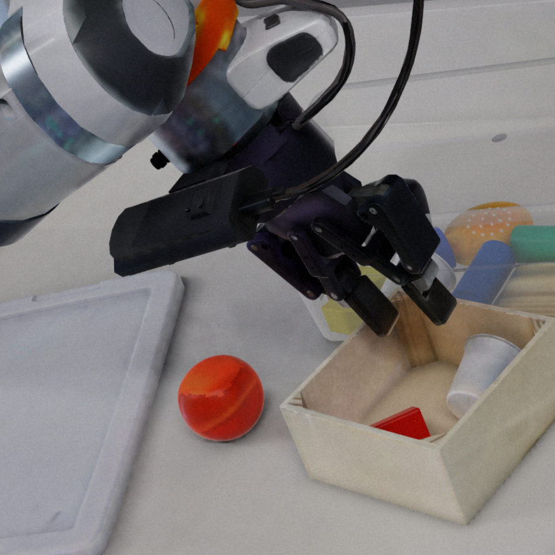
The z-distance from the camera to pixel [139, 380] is 1294 mm.
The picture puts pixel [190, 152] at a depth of 1012 mm.
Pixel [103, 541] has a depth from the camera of 1159 mm.
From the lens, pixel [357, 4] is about 1475 mm away.
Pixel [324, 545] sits 1093 mm from the camera.
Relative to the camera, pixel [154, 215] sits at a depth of 1014 mm.
